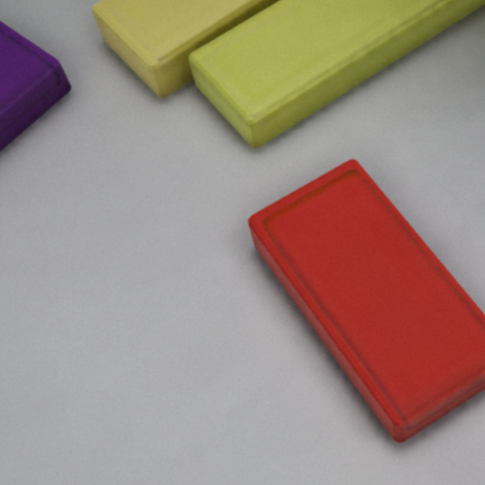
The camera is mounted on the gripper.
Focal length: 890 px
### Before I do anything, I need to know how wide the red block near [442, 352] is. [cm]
About 3.1 cm, judging by the image.

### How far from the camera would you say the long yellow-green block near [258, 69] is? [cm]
Its depth is about 22.7 cm.

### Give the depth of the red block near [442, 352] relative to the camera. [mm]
It's 188 mm away.

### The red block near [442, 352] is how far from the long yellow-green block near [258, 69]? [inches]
Best guess: 3.6 in.

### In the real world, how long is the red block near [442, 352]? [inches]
I'd guess 2.5 in.

